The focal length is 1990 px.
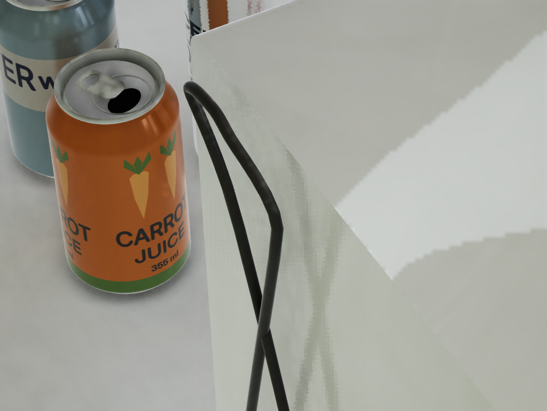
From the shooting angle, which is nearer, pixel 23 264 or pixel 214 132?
pixel 214 132

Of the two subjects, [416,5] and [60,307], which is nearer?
[416,5]

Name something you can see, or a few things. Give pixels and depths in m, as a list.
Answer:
- orange soda can [117,116]: 0.958 m

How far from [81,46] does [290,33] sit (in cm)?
35.1

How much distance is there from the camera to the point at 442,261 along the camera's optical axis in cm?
61.5

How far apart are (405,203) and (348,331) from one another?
53 millimetres

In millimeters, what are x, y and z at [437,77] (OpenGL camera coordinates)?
(56, 43, -677)

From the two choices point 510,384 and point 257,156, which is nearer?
point 510,384

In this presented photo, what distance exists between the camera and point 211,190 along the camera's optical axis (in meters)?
0.745

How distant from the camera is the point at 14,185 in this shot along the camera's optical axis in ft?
3.602

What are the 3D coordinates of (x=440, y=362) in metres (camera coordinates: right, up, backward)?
(0.050, -0.047, -0.597)

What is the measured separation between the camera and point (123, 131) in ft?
3.136

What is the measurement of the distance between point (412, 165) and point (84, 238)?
0.386 m

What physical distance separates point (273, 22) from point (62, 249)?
0.387 meters

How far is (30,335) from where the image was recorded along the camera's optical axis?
1018 mm

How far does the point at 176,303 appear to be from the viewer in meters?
1.031

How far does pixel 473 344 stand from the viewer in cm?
59.0

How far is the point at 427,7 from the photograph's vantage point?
0.705 m
